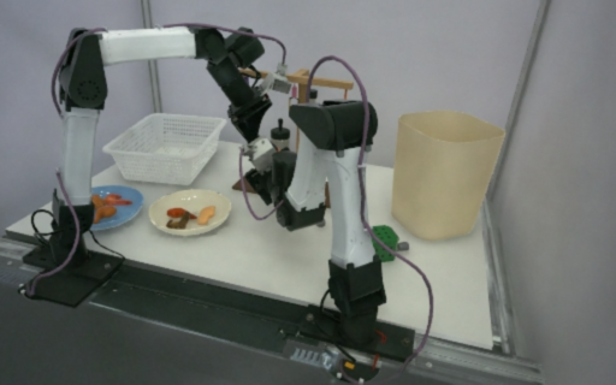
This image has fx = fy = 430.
* **depth at the blue plate @ (132, 194):** 116.3 centimetres.
* **lens-to-white plastic container @ (193, 164) distance:** 122.9 centimetres.
* **the cream trash bin @ (457, 170) depth from viewpoint:** 95.5 centimetres.
* **the spot at pixel (354, 304) depth:** 72.8 centimetres.
